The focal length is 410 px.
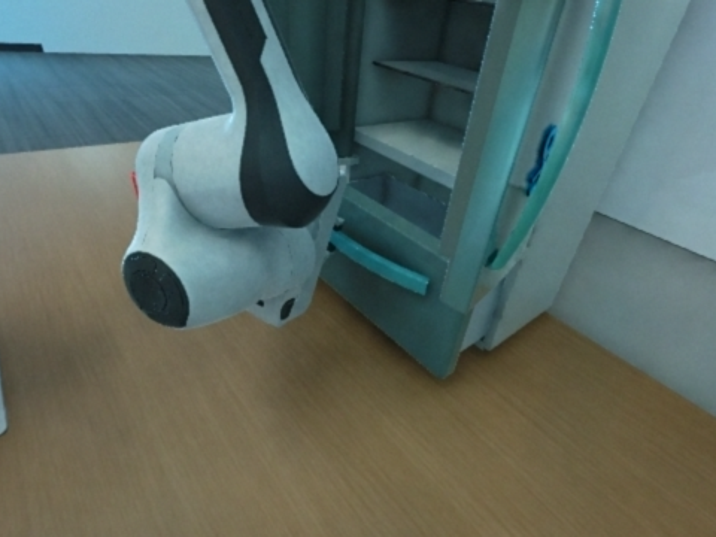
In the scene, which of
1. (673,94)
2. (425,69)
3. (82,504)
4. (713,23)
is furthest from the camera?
(425,69)

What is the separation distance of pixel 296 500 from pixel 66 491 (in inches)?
8.80

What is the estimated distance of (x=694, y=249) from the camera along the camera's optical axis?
567 millimetres

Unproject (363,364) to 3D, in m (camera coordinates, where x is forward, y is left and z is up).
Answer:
(0.589, -0.009, -0.138)

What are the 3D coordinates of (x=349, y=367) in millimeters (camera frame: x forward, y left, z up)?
(582, 10, -140)

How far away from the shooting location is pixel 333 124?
25.98 inches

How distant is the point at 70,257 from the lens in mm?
743

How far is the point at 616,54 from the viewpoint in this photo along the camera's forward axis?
406 mm

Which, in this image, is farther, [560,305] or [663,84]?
[560,305]

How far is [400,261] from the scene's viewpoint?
1.753 feet

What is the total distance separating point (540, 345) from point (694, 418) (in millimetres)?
221

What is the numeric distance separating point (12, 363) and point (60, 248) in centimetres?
28.1

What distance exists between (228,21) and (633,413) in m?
0.655

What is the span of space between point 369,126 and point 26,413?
61.8 cm

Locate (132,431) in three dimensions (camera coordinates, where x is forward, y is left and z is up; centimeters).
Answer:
(47.9, 25.3, -18.4)

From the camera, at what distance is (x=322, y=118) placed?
646mm

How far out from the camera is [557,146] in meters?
0.288

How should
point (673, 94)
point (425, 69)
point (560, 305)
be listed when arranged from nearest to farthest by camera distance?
point (673, 94) < point (425, 69) < point (560, 305)

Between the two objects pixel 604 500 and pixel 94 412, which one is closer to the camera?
pixel 604 500

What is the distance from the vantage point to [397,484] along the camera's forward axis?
44.9cm

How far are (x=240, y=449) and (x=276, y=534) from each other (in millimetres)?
102

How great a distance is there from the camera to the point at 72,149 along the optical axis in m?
1.141

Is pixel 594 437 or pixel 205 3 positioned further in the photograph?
pixel 594 437
